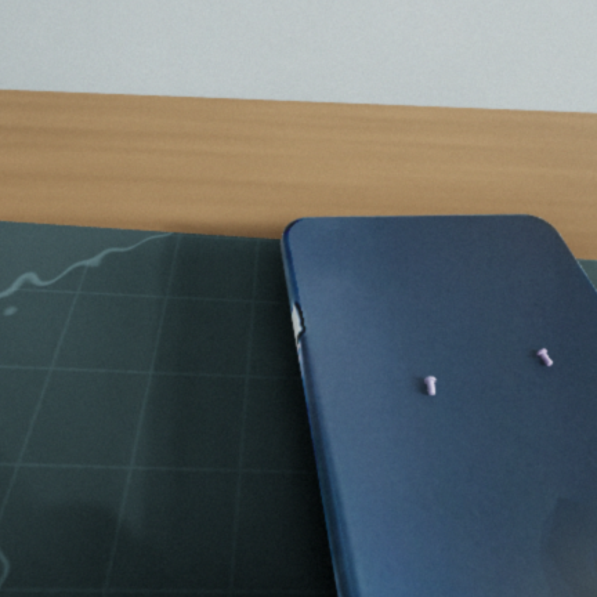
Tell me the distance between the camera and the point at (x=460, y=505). 10 cm
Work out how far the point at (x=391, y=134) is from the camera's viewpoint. 21 cm
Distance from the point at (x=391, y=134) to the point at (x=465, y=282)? 10 cm
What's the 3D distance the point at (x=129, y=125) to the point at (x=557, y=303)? 16 cm
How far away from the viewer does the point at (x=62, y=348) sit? 14 cm
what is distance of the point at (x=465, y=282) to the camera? 13 cm
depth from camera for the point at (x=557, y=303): 13 cm
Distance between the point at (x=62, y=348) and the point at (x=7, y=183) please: 7 cm
